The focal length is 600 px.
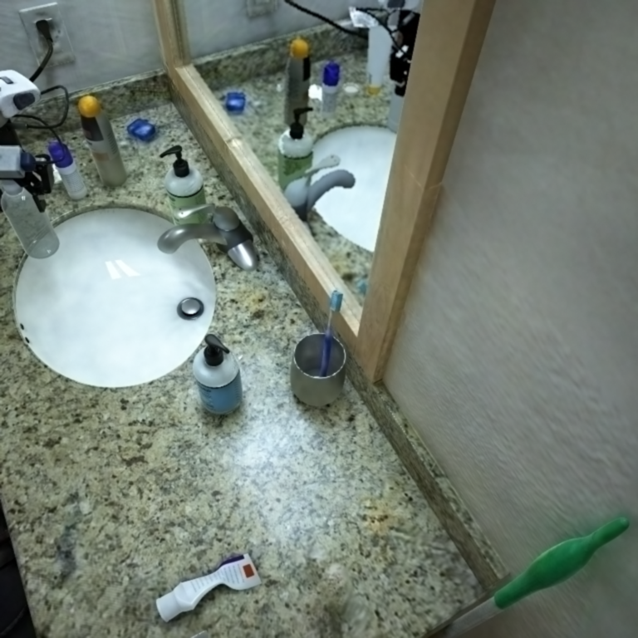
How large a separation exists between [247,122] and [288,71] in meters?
0.24

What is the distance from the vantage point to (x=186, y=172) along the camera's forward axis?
1.05 metres

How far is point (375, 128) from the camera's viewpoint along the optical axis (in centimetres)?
63.8

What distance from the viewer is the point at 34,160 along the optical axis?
81.0 centimetres

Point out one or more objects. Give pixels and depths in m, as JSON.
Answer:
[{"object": "clear bottle", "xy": [35, 240], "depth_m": 1.007}, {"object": "small white tube", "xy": [243, 574], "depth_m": 0.810}, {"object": "green handled stick", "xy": [570, 562], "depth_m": 0.558}, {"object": "blue soap bottle", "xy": [219, 381], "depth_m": 0.856}, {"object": "tap handle", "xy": [223, 218], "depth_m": 1.064}]

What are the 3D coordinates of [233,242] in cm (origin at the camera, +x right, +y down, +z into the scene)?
(-16.0, -14.1, 110.8)

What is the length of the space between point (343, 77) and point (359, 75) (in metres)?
0.04

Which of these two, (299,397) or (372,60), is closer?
(372,60)

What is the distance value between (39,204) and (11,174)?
0.556 ft

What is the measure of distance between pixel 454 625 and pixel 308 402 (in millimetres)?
369

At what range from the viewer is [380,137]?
2.081 feet

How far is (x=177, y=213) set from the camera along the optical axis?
3.331 ft

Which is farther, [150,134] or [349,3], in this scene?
[150,134]

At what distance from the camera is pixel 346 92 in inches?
26.07

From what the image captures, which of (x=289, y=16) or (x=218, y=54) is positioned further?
(x=218, y=54)

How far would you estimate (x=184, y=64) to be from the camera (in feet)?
3.95

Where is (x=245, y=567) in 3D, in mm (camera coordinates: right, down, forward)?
(-100, 338, 810)

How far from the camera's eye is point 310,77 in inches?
28.67
